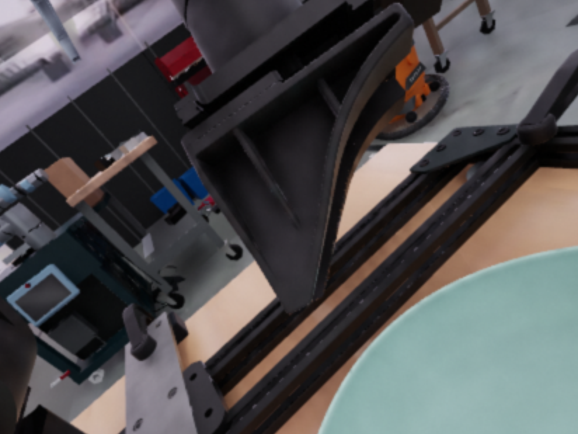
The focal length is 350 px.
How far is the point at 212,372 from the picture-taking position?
0.23 m

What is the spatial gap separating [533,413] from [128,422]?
24.0 centimetres

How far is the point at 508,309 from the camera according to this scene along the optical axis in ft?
0.52

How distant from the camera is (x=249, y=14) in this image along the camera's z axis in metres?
0.16

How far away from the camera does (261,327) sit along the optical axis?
24.4 centimetres

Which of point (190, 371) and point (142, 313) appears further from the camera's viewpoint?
point (142, 313)

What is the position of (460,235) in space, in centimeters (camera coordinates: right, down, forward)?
(11.0, 1.2, 22.7)

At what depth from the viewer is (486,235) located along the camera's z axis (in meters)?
0.23

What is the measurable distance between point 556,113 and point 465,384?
19.5 cm

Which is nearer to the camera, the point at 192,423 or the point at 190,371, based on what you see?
the point at 192,423

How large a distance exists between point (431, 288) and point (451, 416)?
0.08 metres

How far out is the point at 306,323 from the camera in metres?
0.25

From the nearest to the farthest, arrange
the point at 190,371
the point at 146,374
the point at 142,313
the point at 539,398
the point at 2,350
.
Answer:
the point at 539,398
the point at 2,350
the point at 190,371
the point at 146,374
the point at 142,313

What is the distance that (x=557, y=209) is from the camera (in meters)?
0.21

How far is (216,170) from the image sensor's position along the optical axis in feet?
0.52

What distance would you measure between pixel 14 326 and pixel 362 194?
0.29 metres

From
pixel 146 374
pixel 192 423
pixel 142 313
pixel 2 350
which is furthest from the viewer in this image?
pixel 142 313

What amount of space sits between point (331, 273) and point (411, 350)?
100 millimetres

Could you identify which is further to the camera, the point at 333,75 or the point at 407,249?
the point at 407,249

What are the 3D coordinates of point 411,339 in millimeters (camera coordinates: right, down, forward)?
(58, 58, 165)

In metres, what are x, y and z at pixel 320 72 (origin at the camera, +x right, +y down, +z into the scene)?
(0.012, -0.056, 0.139)

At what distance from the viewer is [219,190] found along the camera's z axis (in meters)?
0.15
